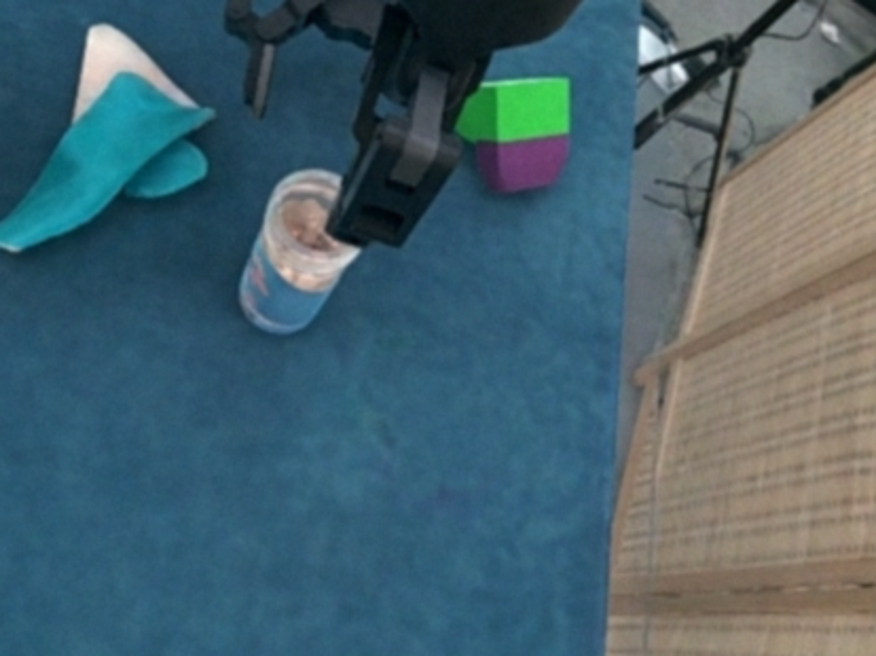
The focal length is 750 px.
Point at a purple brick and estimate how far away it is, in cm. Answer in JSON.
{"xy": [527, 159], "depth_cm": 54.5}
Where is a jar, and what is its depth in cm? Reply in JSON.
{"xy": [274, 303], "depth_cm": 43.0}
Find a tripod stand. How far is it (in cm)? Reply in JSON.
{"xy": [733, 53], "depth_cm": 123.5}
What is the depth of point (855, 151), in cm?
126.8
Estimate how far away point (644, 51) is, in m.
1.835
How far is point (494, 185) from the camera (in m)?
0.550
